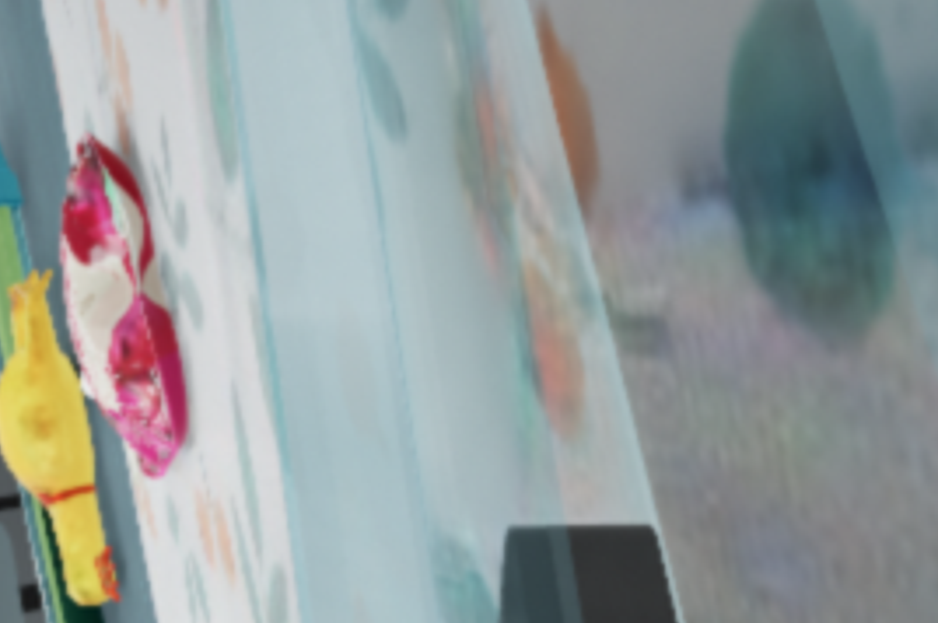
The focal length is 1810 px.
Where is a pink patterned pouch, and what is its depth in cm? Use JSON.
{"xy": [124, 271], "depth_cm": 51.9}
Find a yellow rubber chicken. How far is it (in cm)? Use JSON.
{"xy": [29, 442], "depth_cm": 79.8}
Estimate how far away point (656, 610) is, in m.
0.080
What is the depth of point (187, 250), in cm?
47.0
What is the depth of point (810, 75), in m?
0.158
